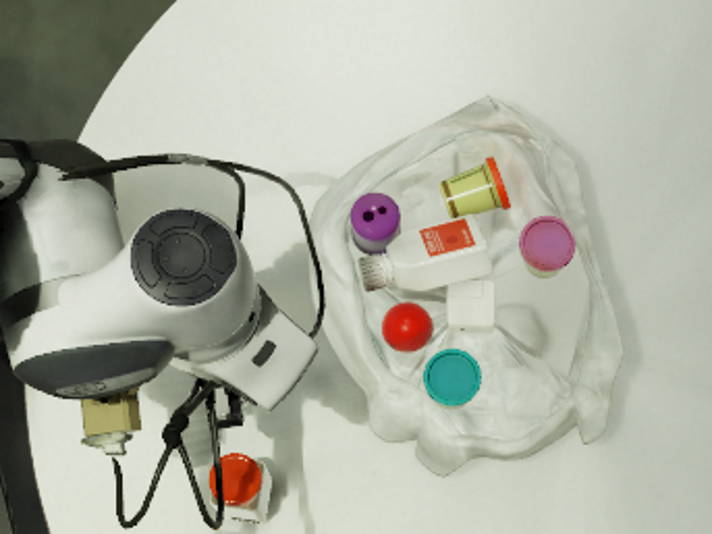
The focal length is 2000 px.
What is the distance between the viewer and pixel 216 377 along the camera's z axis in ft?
4.821

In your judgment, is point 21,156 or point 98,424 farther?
point 98,424

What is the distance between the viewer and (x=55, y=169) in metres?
1.390

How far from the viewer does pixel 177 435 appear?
4.673ft

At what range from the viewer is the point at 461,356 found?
1.742m

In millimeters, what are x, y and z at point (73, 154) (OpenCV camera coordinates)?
(-198, -79, 1403)

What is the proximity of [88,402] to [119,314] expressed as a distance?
0.169 meters

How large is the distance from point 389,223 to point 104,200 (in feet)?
1.350

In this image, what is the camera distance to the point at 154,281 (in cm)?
133.5

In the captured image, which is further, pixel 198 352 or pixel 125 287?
pixel 198 352

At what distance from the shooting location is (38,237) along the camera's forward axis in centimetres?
138.0

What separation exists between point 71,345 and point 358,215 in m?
0.463

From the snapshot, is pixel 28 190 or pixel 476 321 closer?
pixel 28 190

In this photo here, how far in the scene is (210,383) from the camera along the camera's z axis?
148.8 centimetres

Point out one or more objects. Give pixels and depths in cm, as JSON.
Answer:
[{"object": "yellow tub", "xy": [472, 192], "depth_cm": 179.2}, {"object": "white bottle", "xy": [418, 260], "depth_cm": 176.3}]

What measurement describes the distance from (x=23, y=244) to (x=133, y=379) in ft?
0.400

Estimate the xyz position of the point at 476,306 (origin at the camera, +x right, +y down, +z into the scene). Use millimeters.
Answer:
(107, 35, 1777)

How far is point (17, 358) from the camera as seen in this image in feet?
4.527
